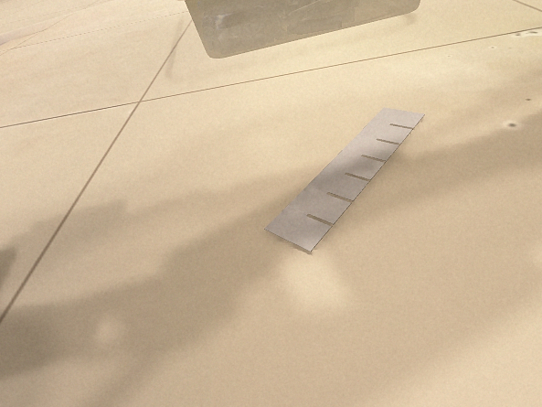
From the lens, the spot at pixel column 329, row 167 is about 20 cm away.
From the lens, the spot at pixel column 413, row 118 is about 22 cm away.
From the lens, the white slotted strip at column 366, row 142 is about 21 cm away.
